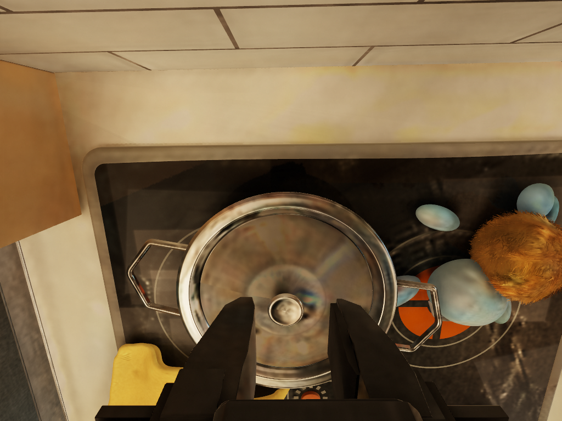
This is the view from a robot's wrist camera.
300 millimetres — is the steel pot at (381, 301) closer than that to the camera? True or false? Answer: true
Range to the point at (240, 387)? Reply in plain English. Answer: The point at (240, 387) appears at a camera distance of 71 millimetres.
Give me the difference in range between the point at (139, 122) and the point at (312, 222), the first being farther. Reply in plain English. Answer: The point at (139, 122) is farther from the camera than the point at (312, 222) by 21 millimetres.
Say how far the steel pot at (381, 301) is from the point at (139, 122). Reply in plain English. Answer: The steel pot at (381, 301) and the point at (139, 122) are 149 millimetres apart.
